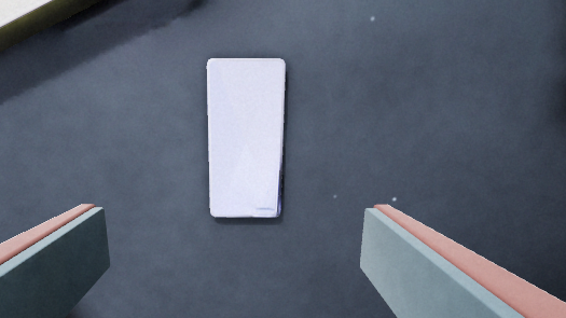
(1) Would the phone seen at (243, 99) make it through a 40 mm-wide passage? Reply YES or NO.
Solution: NO.
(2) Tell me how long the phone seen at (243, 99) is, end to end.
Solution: Somewhere around 150 mm.
